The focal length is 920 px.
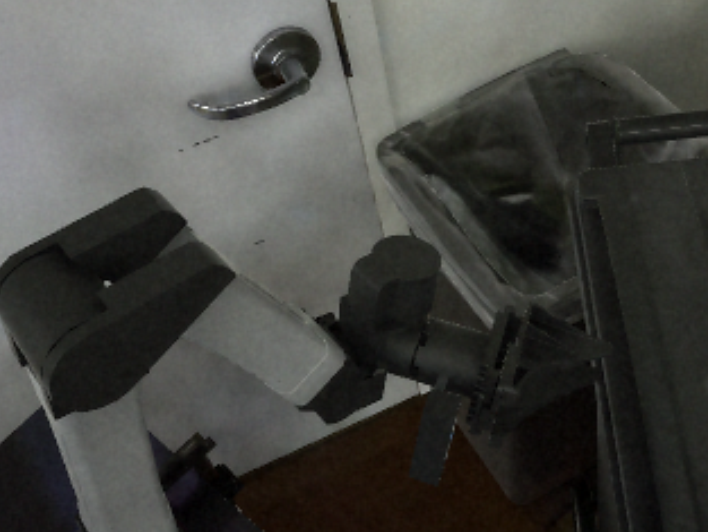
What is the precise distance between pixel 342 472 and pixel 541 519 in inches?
15.08

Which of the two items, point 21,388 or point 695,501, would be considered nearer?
point 695,501

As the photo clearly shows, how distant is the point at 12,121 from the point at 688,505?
82.1 centimetres

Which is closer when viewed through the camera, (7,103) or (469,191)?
(7,103)

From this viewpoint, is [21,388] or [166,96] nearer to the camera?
[166,96]

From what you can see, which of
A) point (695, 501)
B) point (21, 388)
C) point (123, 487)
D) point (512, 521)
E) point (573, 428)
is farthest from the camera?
point (512, 521)

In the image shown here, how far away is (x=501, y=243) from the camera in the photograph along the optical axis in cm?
150.6

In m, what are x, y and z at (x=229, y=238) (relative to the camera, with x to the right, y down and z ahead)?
(-0.179, -0.039, 1.332)

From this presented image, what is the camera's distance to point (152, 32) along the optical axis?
3.462 ft

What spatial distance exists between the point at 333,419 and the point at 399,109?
25.58 inches

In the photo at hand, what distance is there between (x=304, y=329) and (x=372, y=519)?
1.112 m

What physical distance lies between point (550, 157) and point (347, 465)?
75.0cm

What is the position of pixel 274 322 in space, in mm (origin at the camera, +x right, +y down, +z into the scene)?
(-55, 39, 645)

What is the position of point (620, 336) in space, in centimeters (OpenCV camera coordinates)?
(24.2, 6.4, 83.4)

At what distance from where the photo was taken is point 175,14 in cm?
105.0

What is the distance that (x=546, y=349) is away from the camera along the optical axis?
77.3 cm

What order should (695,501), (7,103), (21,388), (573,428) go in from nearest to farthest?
(695,501) < (7,103) < (21,388) < (573,428)

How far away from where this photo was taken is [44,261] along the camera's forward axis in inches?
21.89

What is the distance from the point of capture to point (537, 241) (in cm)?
151.2

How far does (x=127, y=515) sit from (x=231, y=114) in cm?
56.1

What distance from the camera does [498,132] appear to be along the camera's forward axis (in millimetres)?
1345

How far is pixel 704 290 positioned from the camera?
805 mm

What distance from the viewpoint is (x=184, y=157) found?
1.197 meters
